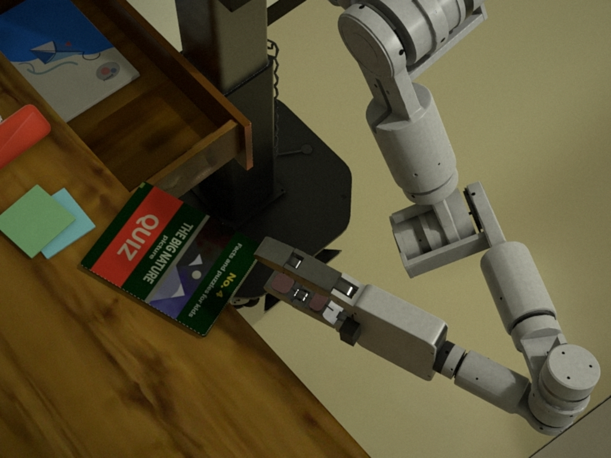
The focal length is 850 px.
What's the camera-distance offset of the surface at (327, 161) beyond the surface at (138, 299)?
0.82 metres

What's the camera-distance offset of the surface at (96, 28) beyond the red glasses case located at (14, 140)?
0.28 metres

What's the camera-distance offset of the surface at (278, 179) beyond the surface at (485, 379)?
0.99 metres

Check which of the surface at (367, 344) and the surface at (264, 220) is farther from the camera.
the surface at (264, 220)

